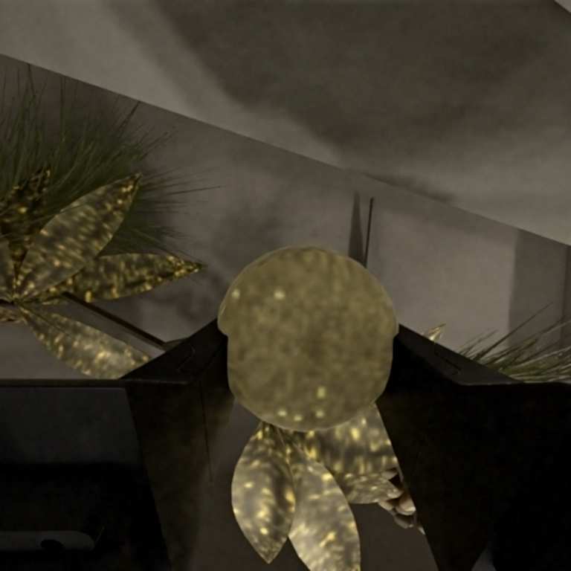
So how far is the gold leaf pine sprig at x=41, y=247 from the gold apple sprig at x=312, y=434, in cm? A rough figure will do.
It comes to 14 cm.
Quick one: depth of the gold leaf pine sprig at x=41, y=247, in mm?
123 mm.
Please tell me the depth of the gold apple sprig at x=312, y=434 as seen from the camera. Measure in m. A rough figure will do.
I'd say 0.10 m.
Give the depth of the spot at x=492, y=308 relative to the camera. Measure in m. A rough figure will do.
Estimated at 0.29 m.
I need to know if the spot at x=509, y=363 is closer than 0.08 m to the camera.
No.
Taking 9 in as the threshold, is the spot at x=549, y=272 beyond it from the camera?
Yes.
